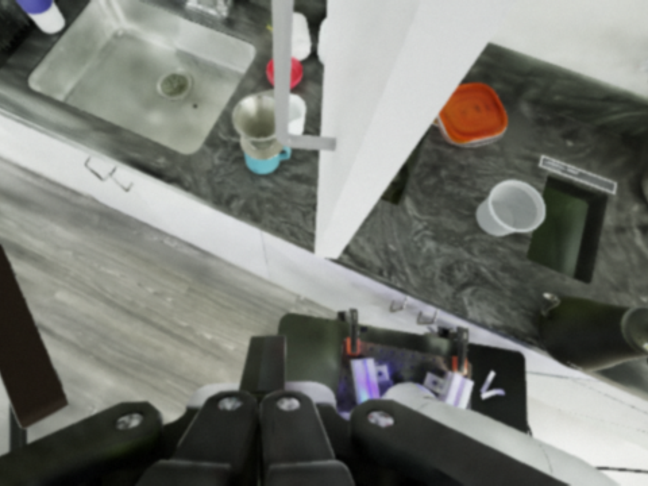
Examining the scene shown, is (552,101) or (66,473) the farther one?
(552,101)

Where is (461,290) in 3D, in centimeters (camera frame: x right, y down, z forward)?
(29.5, 10.6, 77.5)

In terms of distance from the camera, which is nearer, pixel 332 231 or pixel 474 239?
pixel 332 231

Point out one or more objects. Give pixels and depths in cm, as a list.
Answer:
- cabinet door [371,123]: 10.9 cm
- gooseneck kettle [574,319]: 70.3 cm
- translucent plastic tub [506,208]: 84.4 cm

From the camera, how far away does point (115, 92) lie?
97.0 centimetres

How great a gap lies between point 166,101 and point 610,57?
44.39 inches

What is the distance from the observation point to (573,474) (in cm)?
39.9

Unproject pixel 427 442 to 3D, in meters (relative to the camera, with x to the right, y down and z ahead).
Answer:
(0.017, 0.034, 0.060)

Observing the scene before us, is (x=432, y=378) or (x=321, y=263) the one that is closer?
(x=432, y=378)

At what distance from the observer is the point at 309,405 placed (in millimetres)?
69

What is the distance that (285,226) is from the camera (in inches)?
30.10

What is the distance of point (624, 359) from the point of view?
26.01 inches

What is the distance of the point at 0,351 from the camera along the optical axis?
254mm

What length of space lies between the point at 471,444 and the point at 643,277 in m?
1.03

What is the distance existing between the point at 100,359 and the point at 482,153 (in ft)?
5.45

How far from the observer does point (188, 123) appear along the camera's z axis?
0.97 meters

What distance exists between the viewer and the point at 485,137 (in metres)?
0.83

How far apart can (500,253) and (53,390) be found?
84.3 centimetres
